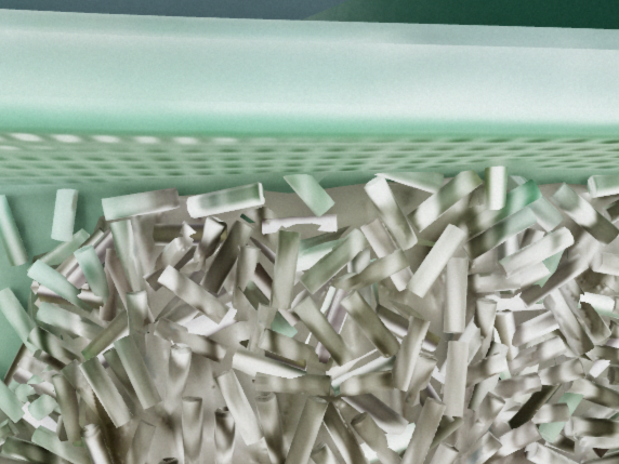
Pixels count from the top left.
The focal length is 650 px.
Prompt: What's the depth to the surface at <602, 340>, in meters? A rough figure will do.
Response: Roughly 0.16 m from the viewpoint.

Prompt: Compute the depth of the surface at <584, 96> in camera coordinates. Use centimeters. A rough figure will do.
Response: Looks like 9 cm.

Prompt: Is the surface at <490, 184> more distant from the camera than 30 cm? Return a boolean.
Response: false

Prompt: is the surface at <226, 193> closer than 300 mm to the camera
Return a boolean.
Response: true

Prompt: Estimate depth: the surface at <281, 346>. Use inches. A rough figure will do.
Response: Approximately 6 in.

